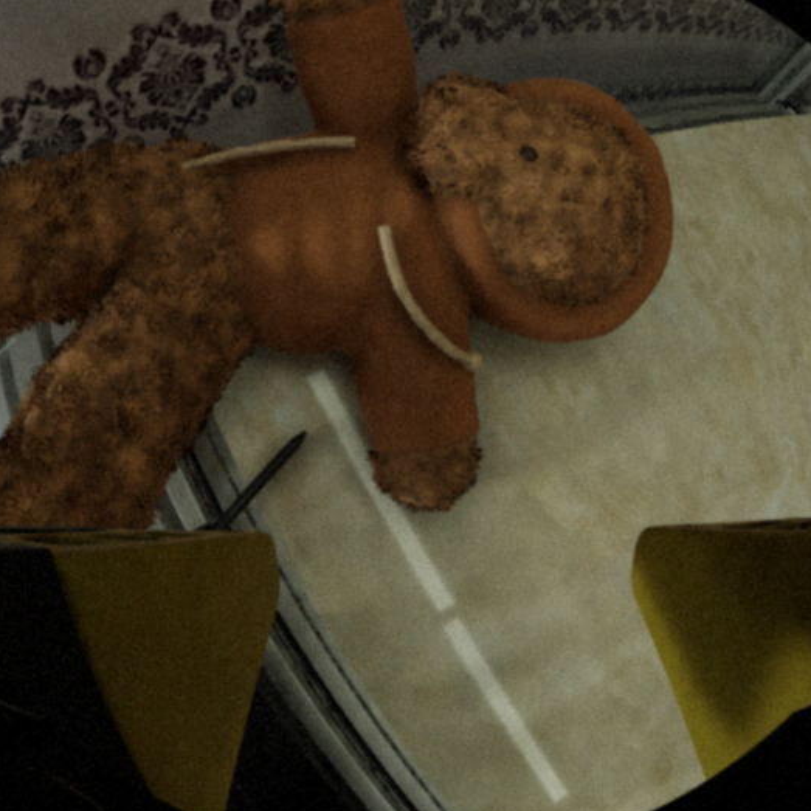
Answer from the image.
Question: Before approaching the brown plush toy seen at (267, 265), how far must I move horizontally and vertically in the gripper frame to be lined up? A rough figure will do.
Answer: Left: 6 cm and up: 7 cm

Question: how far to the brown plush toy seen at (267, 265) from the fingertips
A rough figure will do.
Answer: 12 cm

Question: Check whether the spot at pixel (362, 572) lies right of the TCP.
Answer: No

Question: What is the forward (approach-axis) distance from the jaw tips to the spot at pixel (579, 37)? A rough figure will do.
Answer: 21 cm

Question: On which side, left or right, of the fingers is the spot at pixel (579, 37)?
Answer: Right

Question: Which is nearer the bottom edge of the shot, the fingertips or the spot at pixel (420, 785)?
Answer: The spot at pixel (420, 785)

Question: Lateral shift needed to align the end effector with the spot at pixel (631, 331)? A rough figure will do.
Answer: Right: 10 cm

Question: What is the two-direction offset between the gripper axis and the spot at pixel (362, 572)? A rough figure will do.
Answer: Left: 3 cm and down: 5 cm

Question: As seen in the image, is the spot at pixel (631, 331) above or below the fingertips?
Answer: Above

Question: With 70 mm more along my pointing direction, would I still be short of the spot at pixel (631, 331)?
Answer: Yes

